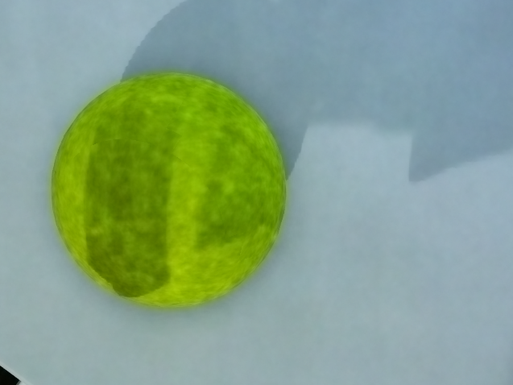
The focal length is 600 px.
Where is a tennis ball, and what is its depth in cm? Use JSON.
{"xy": [124, 198], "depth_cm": 14.0}
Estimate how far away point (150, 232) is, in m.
0.14
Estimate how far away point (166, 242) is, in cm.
14.2
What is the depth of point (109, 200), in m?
0.14
